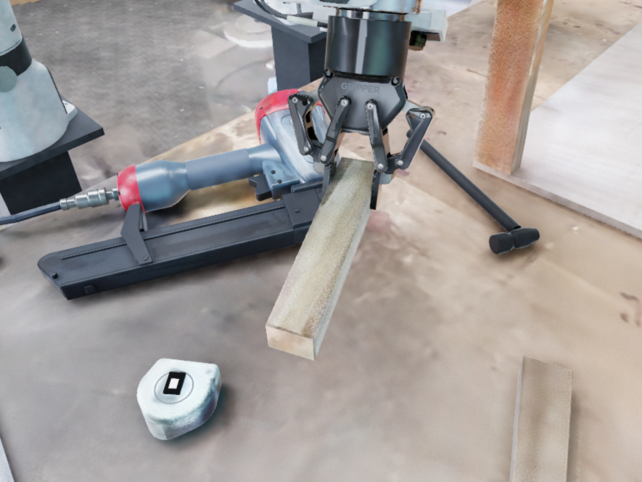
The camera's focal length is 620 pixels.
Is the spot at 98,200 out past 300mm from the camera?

yes

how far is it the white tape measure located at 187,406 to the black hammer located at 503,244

370mm

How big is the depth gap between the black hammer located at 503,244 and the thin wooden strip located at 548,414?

163mm

